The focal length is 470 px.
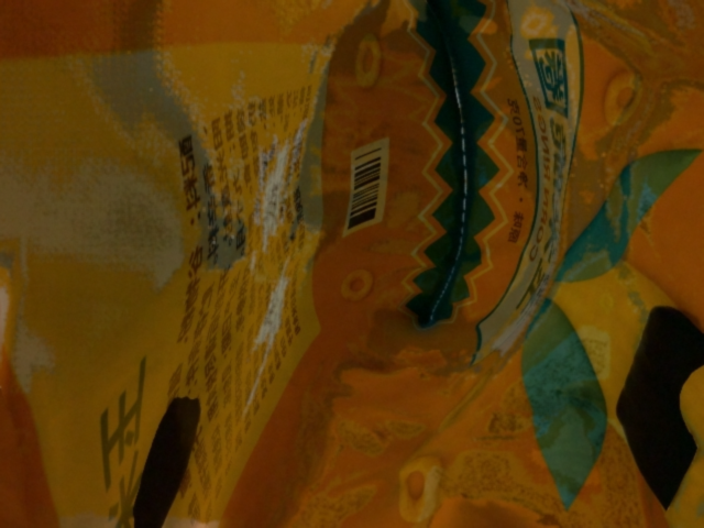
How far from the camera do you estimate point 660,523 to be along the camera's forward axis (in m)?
0.071

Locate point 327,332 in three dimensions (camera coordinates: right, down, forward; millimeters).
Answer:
(-10, 26, 180)

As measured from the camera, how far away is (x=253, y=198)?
3.07 inches

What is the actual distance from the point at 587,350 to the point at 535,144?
9.0 centimetres

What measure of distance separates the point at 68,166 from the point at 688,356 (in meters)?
0.072

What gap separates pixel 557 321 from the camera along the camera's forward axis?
10.8cm

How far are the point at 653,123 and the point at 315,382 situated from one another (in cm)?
12.7

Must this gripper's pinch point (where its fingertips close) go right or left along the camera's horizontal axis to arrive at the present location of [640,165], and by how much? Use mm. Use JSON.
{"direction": "right", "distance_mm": 40}

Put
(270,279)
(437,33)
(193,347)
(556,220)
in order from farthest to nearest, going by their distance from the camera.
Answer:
(437,33), (556,220), (270,279), (193,347)

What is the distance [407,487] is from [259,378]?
47mm

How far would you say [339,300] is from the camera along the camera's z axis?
186 millimetres

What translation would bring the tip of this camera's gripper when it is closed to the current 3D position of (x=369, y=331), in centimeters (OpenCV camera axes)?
(-0.2, 1.4, 12.7)

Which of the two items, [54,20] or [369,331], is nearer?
[54,20]

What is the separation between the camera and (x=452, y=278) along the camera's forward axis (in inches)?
8.59

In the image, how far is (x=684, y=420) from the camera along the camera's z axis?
61 millimetres

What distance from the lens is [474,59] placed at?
17.4 centimetres

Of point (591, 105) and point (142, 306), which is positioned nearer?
point (142, 306)

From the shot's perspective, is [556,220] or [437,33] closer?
[556,220]

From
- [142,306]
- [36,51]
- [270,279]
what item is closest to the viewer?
[36,51]

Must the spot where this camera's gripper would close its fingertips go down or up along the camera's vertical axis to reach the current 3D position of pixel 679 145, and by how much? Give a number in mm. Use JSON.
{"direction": "up", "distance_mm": 33}

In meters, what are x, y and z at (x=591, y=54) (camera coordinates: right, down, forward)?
(0.054, -0.048, 0.106)

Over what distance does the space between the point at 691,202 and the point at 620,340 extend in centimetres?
3.1

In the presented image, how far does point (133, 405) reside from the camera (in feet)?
0.164

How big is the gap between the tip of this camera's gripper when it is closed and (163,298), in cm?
4.0

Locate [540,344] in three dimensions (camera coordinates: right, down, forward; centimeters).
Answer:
(4.4, 1.9, 11.0)

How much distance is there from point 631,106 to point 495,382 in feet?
0.230

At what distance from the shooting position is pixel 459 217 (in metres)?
0.200
